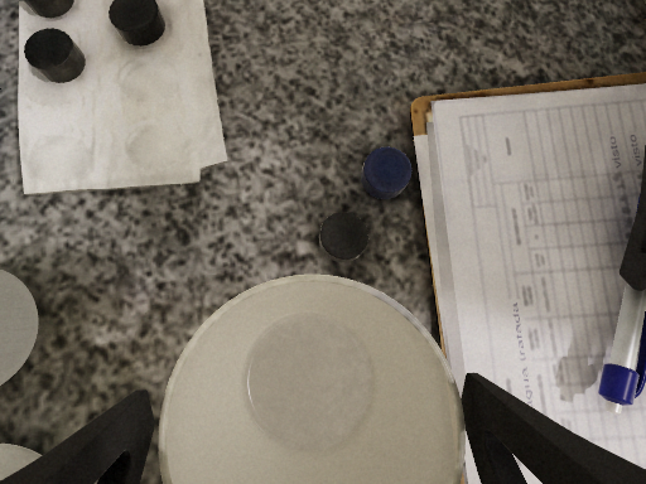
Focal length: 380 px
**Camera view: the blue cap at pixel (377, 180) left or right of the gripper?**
right

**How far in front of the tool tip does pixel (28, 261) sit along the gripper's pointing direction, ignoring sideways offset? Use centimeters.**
around 9.9 centimeters

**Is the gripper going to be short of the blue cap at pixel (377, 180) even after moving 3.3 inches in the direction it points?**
yep

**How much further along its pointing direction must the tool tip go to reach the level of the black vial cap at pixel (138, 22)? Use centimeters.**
around 16.0 centimeters

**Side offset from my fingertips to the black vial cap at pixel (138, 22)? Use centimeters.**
left: 9.0 centimeters

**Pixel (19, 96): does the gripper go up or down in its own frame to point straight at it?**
up

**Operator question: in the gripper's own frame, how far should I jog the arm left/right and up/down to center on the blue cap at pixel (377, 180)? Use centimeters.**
right: 3.7 centimeters / up: 3.4 centimeters

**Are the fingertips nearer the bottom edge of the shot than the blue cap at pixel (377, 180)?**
yep

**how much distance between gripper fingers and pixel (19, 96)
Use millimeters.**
around 228 millimeters

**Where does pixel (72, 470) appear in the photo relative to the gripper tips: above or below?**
below

